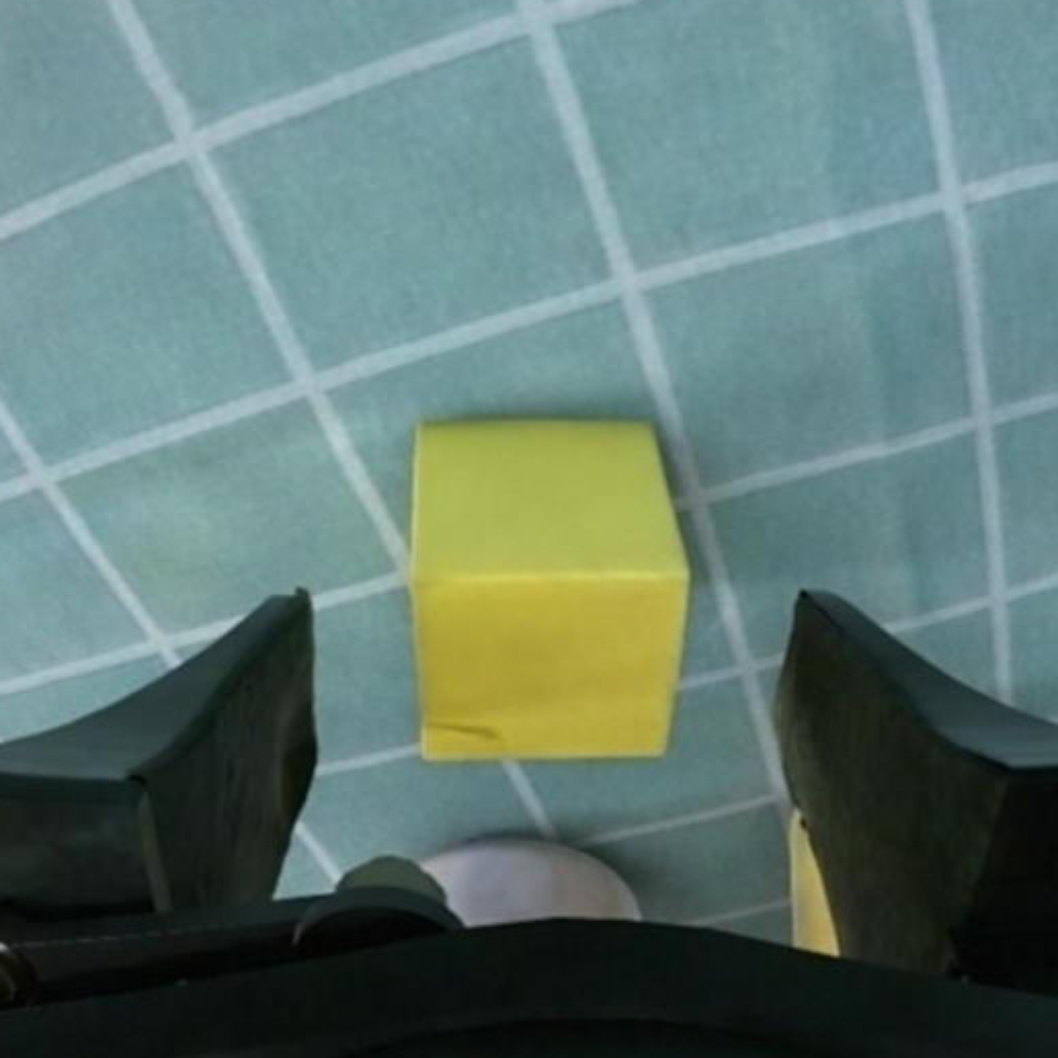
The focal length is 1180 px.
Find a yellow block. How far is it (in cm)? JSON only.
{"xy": [505, 609], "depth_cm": 14.5}
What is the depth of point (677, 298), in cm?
15.8
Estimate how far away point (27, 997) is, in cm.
8.2
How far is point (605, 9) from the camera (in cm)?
13.3
